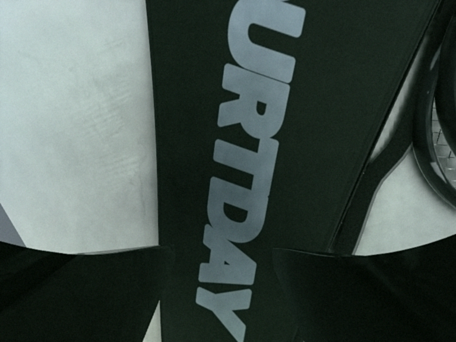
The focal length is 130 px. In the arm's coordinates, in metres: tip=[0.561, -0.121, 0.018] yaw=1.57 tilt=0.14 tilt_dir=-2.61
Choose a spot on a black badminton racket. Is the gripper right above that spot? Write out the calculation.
Black badminton racket: pixel (429, 167)
Spot straight below the gripper: (224, 227)
Offset right in the image: about 0.149 m
Offset up in the image: about 0.053 m
Image right, in the arm's axes = (cos(yaw), sin(yaw)) = (cos(1.57), sin(1.57)) = (0.001, 1.000)
Image up, in the arm's axes = (-sin(yaw), cos(yaw)) = (-1.000, 0.001)
Move = offset right * image right + offset up * image up = 0.149 * (0.001, 1.000) + 0.053 * (-1.000, 0.001) = (-0.053, 0.149) m
New position = tip + move = (0.561, -0.121) + (-0.053, 0.149) = (0.508, 0.028) m
Length of the move = sqrt((-0.053)^2 + 0.149^2) = 0.158 m
Lined up (within 0.02 m)? 0.158 >= 0.02, so no
